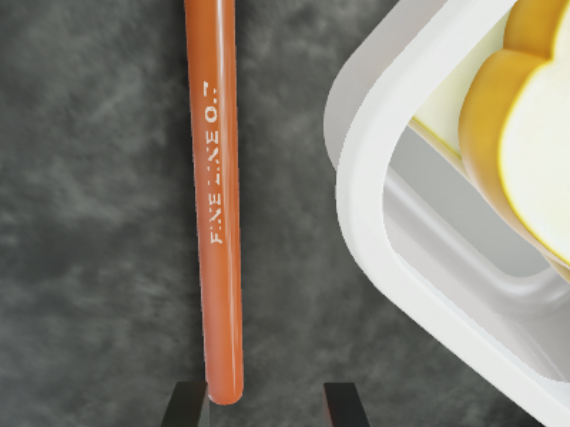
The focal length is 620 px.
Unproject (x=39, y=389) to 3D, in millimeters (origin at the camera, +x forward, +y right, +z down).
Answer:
(193, -78, 56)

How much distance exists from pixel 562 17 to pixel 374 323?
11.0cm

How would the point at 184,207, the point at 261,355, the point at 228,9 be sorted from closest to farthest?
the point at 228,9 → the point at 184,207 → the point at 261,355

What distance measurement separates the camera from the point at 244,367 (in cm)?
20.5

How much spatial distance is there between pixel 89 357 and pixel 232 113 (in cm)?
9.1

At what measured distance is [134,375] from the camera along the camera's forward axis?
0.198 metres

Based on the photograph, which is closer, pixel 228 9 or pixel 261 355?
pixel 228 9

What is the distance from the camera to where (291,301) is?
199mm

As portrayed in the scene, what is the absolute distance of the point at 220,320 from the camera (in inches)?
7.19

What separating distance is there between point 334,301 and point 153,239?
0.062 m

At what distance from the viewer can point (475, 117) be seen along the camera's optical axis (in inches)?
5.99

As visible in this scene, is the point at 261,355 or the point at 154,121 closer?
the point at 154,121

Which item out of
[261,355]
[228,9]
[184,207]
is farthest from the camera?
[261,355]

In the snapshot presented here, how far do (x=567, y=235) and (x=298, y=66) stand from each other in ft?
0.268

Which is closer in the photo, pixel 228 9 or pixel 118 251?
pixel 228 9

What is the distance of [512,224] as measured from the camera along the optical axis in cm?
16.1

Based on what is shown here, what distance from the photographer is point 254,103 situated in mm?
172

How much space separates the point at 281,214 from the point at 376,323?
0.177ft

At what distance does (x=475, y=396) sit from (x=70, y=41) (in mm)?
183

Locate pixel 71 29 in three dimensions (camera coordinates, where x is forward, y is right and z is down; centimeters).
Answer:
(15.6, -5.3, -4.5)

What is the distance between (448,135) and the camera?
0.163 meters

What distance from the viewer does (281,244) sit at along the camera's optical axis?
19.0 cm

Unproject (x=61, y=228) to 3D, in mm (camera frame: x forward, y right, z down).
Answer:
(174, -63, 4)
